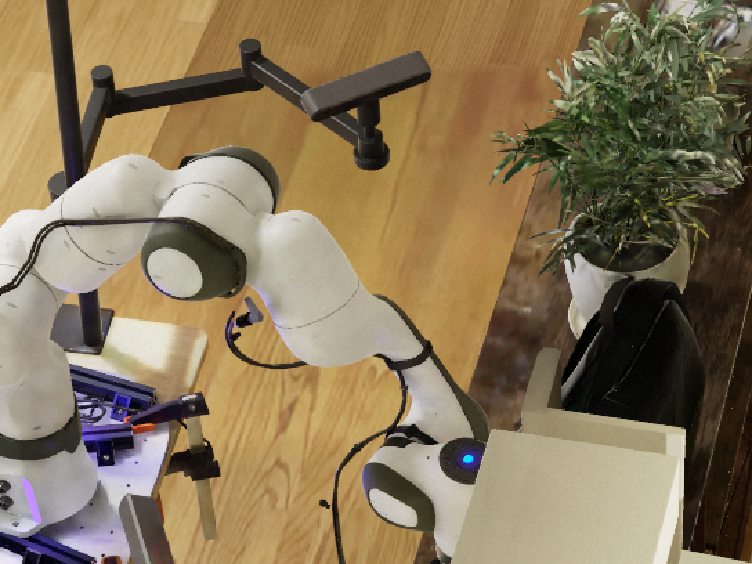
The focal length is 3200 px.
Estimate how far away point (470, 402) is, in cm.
381.7
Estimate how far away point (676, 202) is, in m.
4.260
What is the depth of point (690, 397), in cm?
406.3
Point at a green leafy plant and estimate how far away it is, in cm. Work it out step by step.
Position in the image: (657, 159)
Edges: (537, 277), (717, 51)
Size in pixels = sqrt((717 - 537)^2 + (277 - 51)^2) = 289 px
Actual size ≈ 40.3 cm
Depth = focal length * actual size / size in pixels = 3200 * 40.3 / 289 = 446.2 cm
